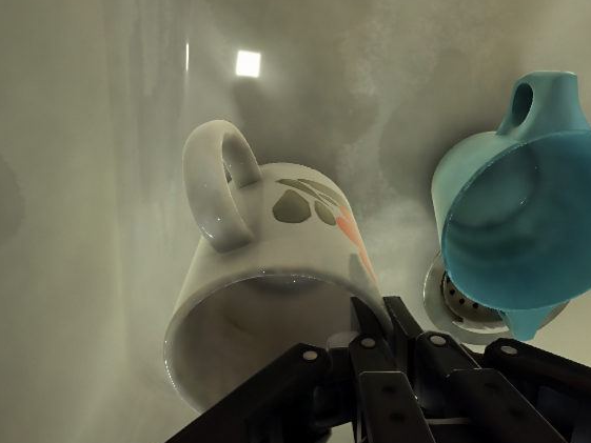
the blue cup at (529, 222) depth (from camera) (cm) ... 24.1
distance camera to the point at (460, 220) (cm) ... 25.4
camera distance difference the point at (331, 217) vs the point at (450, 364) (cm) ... 5.7
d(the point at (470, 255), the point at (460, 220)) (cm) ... 3.0
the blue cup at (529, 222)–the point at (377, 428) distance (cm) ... 21.3
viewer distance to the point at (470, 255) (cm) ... 23.3
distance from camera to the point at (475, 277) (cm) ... 21.8
